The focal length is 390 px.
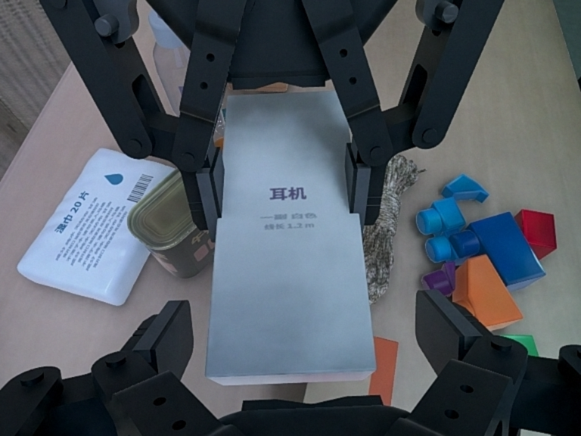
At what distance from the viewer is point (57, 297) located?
0.387 m

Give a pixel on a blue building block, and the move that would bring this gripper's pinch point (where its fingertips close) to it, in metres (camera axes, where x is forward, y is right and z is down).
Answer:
[485, 232], offset (0.214, 0.180, -0.023)

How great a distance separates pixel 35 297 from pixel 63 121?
23.3 cm

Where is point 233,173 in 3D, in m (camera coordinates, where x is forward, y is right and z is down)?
(0.171, -0.025, -0.020)

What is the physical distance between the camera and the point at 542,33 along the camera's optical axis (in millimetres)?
557

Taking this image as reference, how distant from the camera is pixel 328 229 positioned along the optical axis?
0.157 m

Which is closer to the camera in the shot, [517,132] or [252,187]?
[252,187]

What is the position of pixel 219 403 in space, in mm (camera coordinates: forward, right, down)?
(339, -62, 162)

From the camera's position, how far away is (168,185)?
35.2 centimetres

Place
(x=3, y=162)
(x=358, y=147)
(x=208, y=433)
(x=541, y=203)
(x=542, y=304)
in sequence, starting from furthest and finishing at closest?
(x=3, y=162) → (x=541, y=203) → (x=542, y=304) → (x=358, y=147) → (x=208, y=433)

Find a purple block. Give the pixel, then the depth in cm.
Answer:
(436,280), 36.2 cm

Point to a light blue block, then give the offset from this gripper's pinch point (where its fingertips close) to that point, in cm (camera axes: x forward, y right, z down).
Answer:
[457, 190], offset (26.2, 17.4, -6.7)

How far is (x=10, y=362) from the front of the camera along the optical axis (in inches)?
14.10

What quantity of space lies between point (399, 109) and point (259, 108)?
0.071 meters

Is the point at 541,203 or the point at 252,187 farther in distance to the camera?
the point at 541,203

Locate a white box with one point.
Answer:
(291, 161)

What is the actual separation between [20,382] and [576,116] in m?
0.599

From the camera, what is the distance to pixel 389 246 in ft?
1.239

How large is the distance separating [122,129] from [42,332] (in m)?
0.327

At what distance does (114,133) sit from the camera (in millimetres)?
136

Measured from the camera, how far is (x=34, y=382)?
0.306 feet
